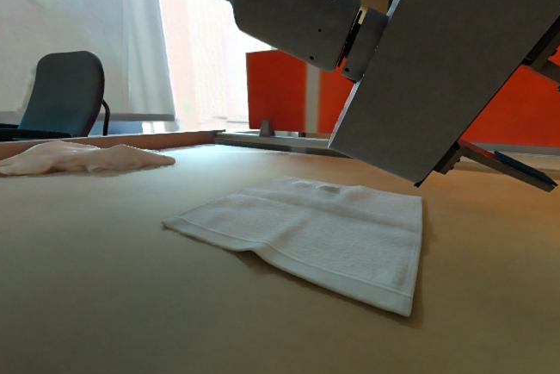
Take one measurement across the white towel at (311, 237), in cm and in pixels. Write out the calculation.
Actual size ≈ 30.5 cm
Edges: (180, 213), (419, 257)
Apparent size = sqrt((419 - 180)^2 + (257 - 213)^2) = 243 px
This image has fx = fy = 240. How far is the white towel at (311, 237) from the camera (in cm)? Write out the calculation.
Depth = focal length * actual size / apparent size = 240 * 30.5 / 243 = 30.1 cm
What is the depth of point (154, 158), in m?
0.626
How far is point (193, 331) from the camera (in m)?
0.161
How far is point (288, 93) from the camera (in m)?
0.948
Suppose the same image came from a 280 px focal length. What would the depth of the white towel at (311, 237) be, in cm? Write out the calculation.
Depth = focal length * actual size / apparent size = 280 * 30.5 / 243 = 35.1 cm
